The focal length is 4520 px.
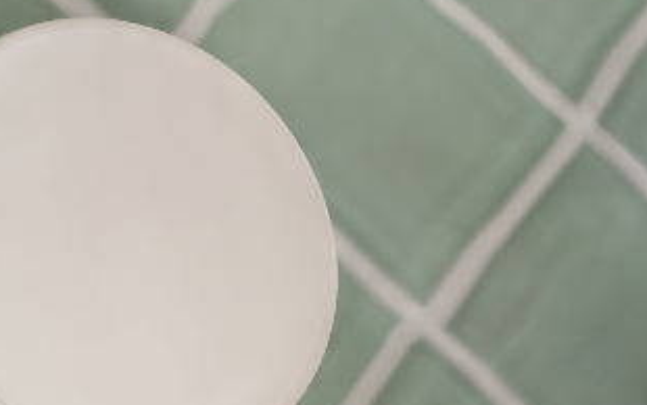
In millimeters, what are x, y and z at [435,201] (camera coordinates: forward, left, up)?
(581, -14, 0)

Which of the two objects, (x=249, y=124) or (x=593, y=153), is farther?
(x=593, y=153)

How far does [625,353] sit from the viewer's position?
0.587m

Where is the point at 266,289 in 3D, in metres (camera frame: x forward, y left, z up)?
(0.509, 0.006, -0.010)

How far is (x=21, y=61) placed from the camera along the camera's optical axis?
0.504m

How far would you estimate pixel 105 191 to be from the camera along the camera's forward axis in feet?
1.653

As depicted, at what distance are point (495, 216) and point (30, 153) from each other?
3.93 inches

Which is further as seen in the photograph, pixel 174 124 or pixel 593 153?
pixel 593 153

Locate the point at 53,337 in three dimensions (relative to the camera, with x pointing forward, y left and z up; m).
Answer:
(0.495, 0.030, -0.015)

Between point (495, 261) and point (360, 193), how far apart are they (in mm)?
20

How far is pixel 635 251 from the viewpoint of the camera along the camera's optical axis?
1.944ft

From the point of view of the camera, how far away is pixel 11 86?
1.650ft

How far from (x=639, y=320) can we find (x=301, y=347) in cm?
9.2

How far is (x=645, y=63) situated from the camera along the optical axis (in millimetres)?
603

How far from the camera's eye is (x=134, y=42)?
0.512 m

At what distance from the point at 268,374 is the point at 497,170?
8.9 cm

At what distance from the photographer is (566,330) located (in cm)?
58.4

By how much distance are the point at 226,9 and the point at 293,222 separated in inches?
2.72

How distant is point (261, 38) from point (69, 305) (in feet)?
0.291

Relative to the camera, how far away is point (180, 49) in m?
0.514
